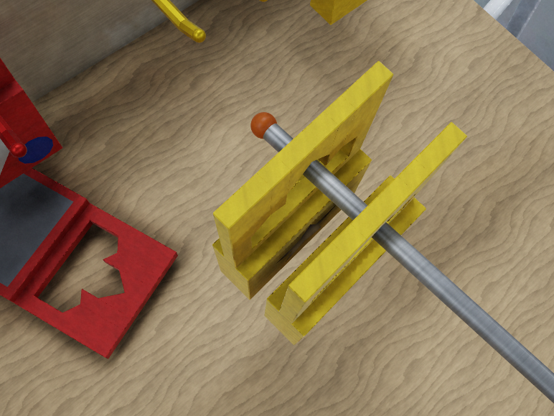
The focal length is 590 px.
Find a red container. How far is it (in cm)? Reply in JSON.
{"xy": [16, 226], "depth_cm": 31.1}
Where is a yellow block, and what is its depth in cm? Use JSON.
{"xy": [353, 247], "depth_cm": 15.1}
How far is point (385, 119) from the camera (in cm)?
37.0
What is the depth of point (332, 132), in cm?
16.1
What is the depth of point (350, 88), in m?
0.164
